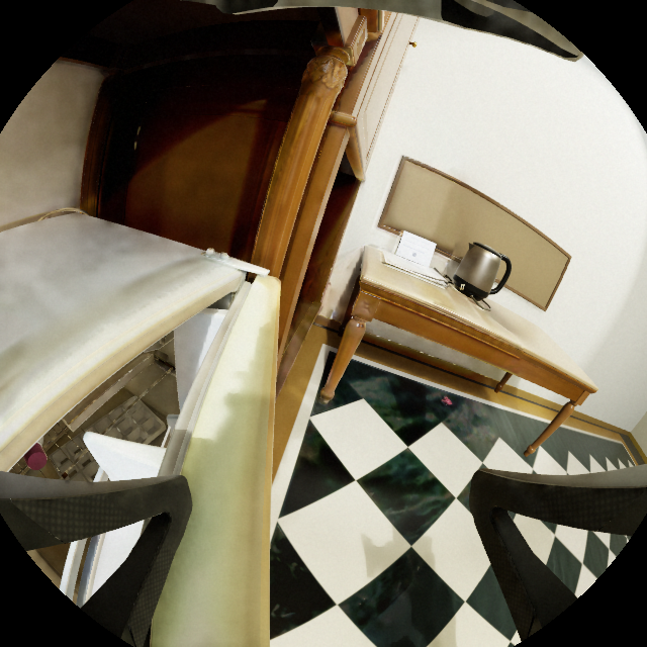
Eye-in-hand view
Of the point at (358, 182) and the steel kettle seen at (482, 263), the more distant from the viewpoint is the point at (358, 182).
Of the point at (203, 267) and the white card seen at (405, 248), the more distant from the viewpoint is the white card seen at (405, 248).
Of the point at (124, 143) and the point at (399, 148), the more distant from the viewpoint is the point at (399, 148).
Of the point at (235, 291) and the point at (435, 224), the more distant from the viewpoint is the point at (435, 224).
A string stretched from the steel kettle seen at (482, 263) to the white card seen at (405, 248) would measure 307 millimetres.
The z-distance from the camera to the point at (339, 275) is 1106 millimetres.
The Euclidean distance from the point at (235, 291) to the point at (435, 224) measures 922 millimetres.
